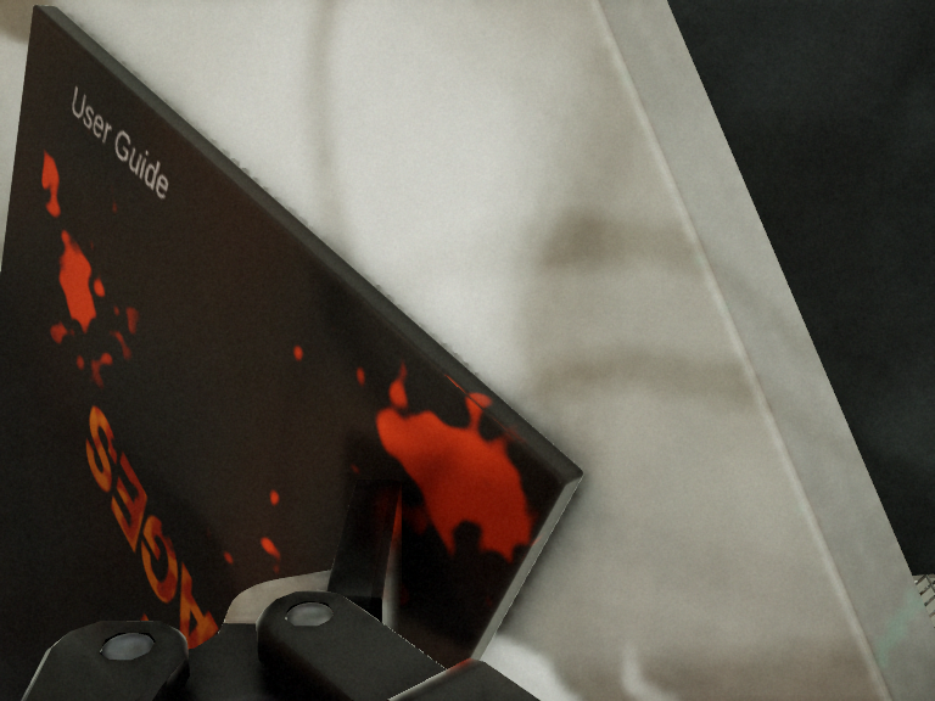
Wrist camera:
> Suppose you drive the end effector forward by 0.82 centimeters. Would you still come up short of the spot at (x=206, y=421)? Reply YES or NO.
YES
> Do you need to move left to be aligned with the spot at (x=206, y=421)? Reply YES or NO.
YES
> Guess how far the spot at (x=857, y=55) is from the lens.
20.1 centimeters
> Give the horizontal offset in the image from the fingertips to the spot at (x=60, y=261).
Left: 11.9 centimeters
> Estimate the distance between the camera and the spot at (x=60, y=261).
21.0 centimeters
